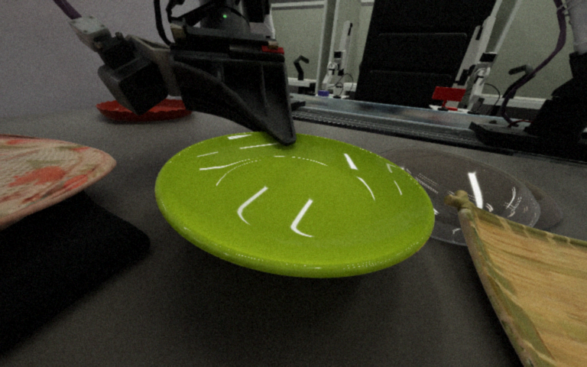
* **point-to-point distance the yellow green plate at (x=325, y=189)–the surface at (x=476, y=21):** 141 cm.
* **point-to-point distance the surface at (x=41, y=127)–the surface at (x=47, y=36):** 25 cm.
* **point-to-point distance the surface at (x=298, y=214)–the surface at (x=44, y=319):** 12 cm.
* **point-to-point distance the surface at (x=374, y=349)–the surface at (x=501, y=296):** 7 cm.
* **the yellow green plate at (x=325, y=189) distance to camera:** 13 cm.
* **camera-nearest of the surface at (x=476, y=21) and the surface at (x=41, y=127):** The surface at (x=41, y=127).
* **the surface at (x=374, y=349) depth (from camera):** 9 cm.
